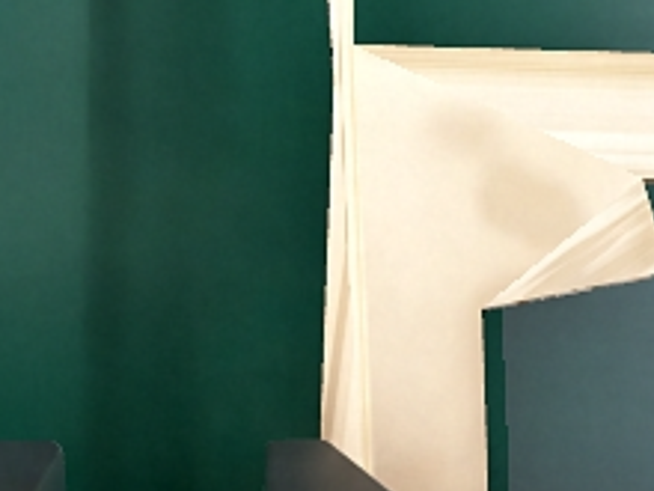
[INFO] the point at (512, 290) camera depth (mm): 92
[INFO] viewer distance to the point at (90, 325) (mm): 121
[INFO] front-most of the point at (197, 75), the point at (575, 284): point at (575, 284)
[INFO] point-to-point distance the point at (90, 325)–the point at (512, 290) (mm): 46
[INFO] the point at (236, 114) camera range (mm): 126
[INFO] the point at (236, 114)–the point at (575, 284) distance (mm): 46
